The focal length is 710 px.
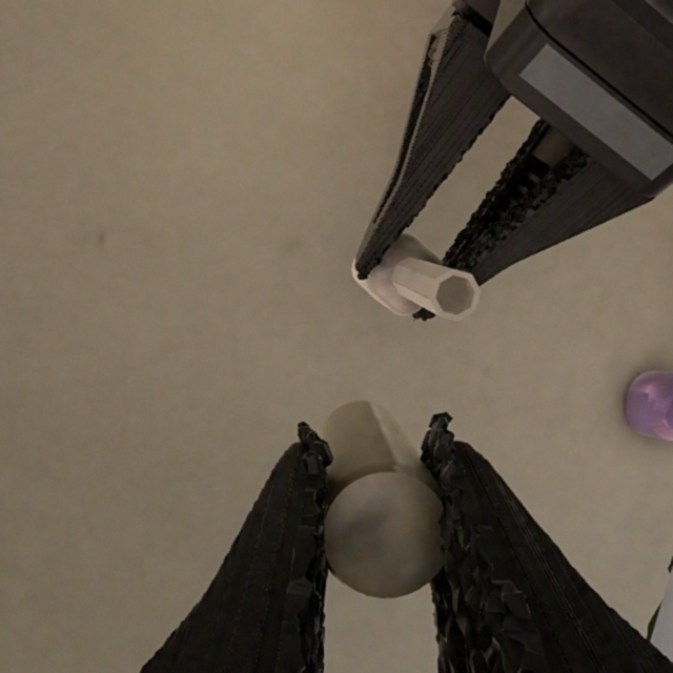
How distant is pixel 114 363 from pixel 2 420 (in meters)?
0.05

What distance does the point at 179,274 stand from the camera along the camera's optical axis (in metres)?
0.30

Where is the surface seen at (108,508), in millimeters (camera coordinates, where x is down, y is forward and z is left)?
(71, 293, 93)

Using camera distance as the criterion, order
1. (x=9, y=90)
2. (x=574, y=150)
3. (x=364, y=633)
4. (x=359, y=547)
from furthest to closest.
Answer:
(x=364, y=633), (x=9, y=90), (x=574, y=150), (x=359, y=547)

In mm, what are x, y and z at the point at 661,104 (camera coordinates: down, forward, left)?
(-38, 116, -53)

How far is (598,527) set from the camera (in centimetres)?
35.8

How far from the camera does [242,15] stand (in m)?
0.30

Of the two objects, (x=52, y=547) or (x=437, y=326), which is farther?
(x=437, y=326)

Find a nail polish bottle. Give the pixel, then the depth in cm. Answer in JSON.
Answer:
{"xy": [435, 286], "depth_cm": 16.4}

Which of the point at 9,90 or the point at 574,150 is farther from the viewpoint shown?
the point at 9,90

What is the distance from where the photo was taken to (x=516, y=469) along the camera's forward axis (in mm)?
345

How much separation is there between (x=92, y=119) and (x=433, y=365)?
0.595ft

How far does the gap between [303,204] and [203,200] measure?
4.3 cm

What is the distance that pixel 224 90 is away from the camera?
30.2 centimetres

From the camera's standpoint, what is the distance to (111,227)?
291mm

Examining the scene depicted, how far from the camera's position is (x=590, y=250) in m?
0.35

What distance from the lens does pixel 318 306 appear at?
31.5 cm

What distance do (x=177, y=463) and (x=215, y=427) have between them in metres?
0.02
